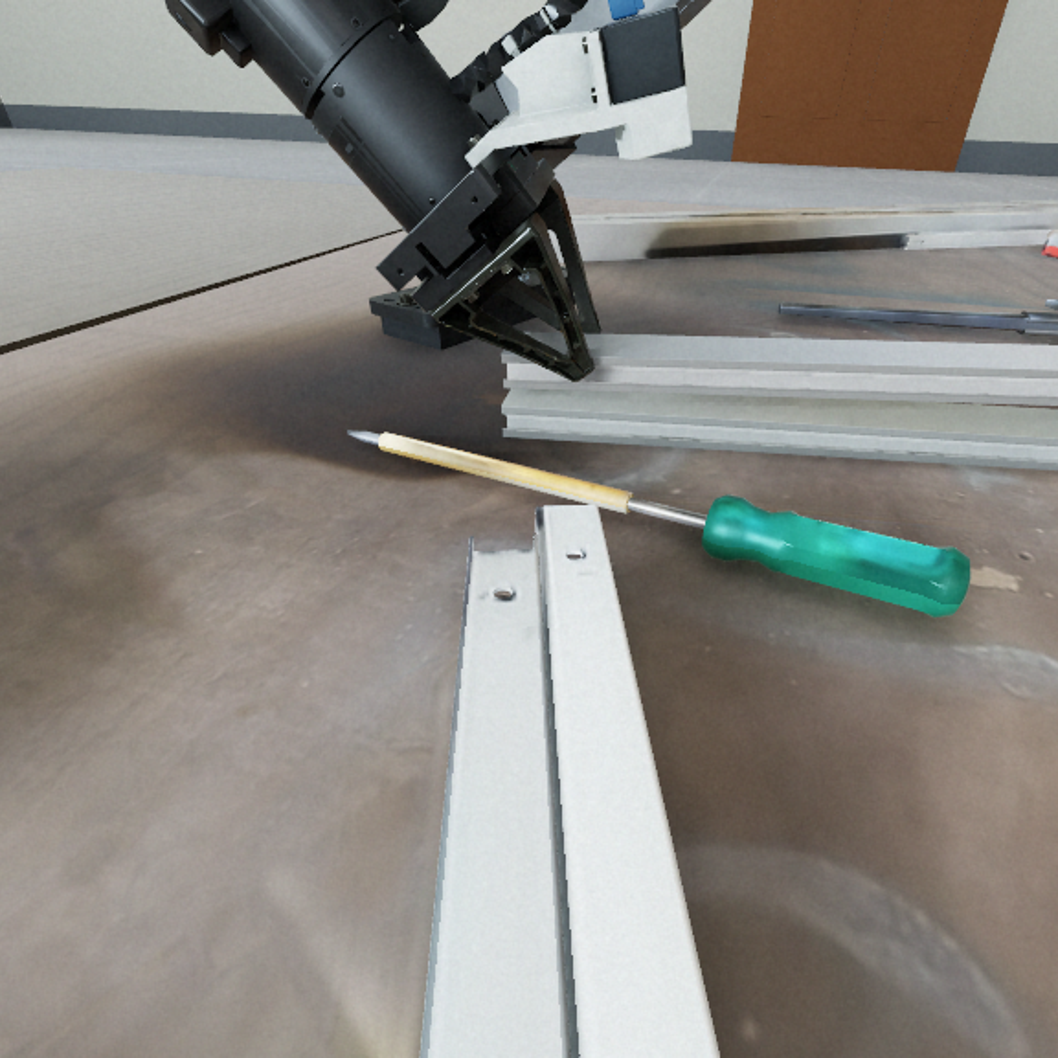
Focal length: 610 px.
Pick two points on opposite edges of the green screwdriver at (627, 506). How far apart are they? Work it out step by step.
True span ≈ 26.3 cm
Opposite edges: (380, 448), (967, 587)
Span in pixels = √((967 - 380)² + (587 - 448)²) = 603 px
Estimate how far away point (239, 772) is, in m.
0.16
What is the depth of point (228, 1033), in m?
0.12
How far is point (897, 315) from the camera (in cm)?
52.8
